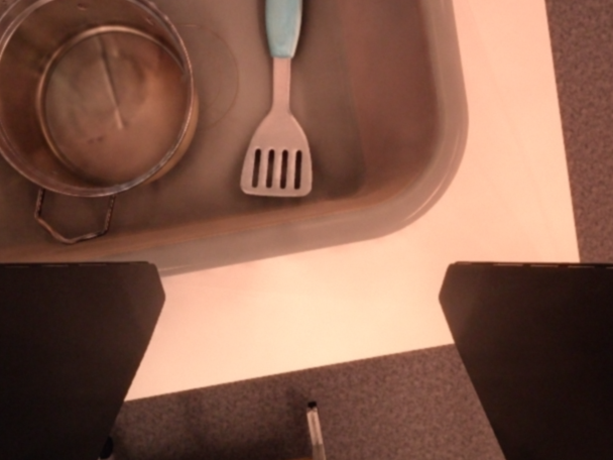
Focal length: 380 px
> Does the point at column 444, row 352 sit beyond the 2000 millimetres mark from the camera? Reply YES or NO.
NO
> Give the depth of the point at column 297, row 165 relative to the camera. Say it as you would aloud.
two hundred nine millimetres
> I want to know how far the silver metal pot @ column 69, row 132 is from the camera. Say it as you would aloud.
two hundred six millimetres
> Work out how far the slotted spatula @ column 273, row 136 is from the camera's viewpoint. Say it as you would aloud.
two hundred four millimetres
